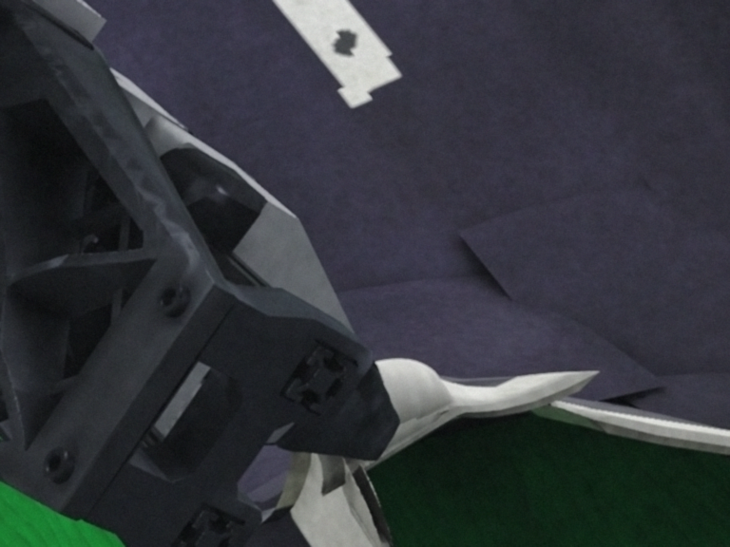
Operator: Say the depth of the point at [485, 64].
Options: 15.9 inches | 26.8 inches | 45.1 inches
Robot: 26.8 inches
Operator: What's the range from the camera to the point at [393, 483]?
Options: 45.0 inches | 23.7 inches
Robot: 23.7 inches
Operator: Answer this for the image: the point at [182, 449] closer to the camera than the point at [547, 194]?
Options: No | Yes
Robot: Yes
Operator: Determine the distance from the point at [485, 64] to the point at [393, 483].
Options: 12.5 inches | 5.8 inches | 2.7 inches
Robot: 5.8 inches
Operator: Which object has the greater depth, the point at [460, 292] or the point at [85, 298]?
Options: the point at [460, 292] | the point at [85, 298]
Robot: the point at [460, 292]
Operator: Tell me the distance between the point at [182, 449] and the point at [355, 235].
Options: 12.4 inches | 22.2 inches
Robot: 12.4 inches
